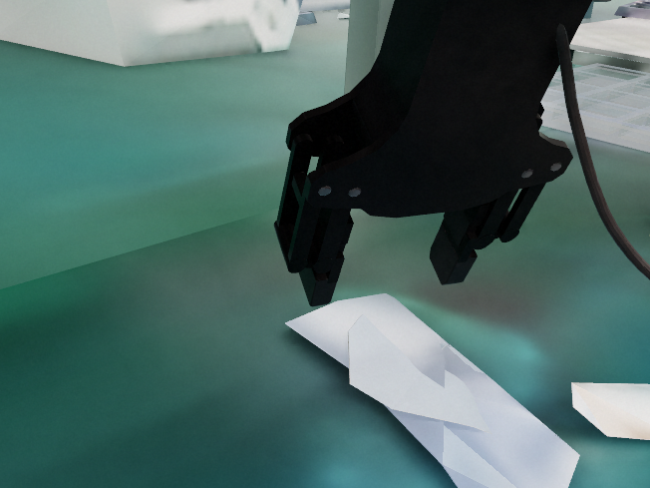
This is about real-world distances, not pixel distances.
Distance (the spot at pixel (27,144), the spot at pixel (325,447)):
16.3 inches
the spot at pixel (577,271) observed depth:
17.7 inches
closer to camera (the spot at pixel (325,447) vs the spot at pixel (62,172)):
the spot at pixel (325,447)
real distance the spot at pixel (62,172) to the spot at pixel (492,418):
14.5 inches
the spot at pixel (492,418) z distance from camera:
12.0 inches
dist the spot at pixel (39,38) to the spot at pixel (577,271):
27.9 inches
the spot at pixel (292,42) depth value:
41.3 inches
